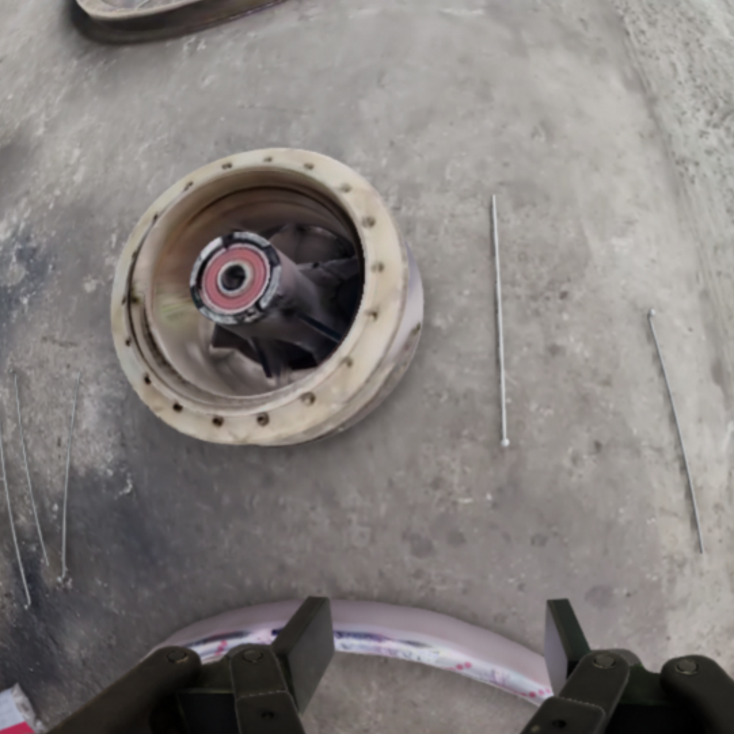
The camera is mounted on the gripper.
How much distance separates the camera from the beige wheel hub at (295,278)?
9.8in

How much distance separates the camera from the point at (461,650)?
9.1in

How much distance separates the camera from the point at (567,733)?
2.4in

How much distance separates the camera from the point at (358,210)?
9.2in

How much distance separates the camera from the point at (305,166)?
9.7in

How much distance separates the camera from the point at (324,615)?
5.5in

